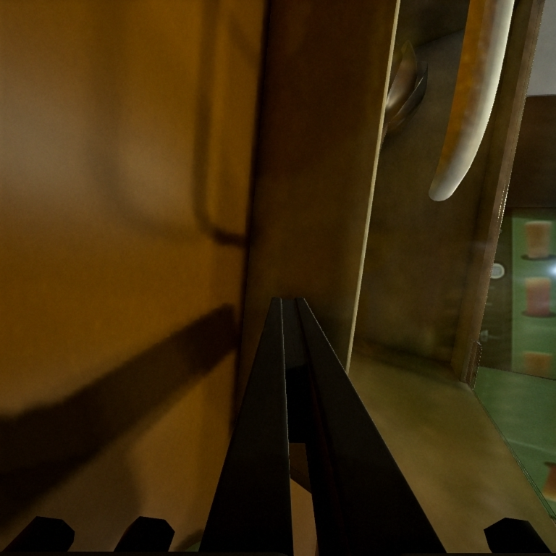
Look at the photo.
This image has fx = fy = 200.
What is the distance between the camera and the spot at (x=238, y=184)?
Around 92 mm.

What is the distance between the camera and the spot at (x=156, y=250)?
Around 66 mm.

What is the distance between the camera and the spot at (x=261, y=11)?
Around 90 mm.

